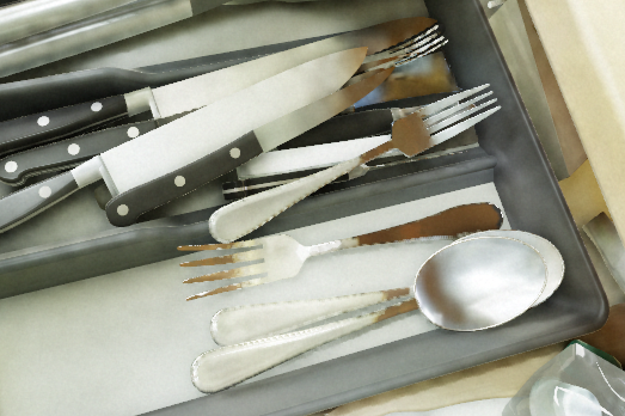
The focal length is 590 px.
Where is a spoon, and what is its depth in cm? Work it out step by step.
Pixel: (257, 316)
Opposite edges: (210, 330), (413, 286)
Size in pixels = √((413 - 210)² + (330 - 286)²) = 208 px
Real size ≈ 13.0 cm
Distance from the camera = focal length × real size / size in pixels = 590 × 13.0 / 208 = 36.9 cm
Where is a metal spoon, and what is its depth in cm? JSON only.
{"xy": [451, 276], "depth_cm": 37.9}
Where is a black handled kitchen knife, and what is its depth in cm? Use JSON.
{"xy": [25, 129], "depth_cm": 36.7}
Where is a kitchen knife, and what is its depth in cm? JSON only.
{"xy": [133, 199], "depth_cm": 35.8}
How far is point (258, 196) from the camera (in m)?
0.376
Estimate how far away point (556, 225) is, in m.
0.378
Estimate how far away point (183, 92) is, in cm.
39.5
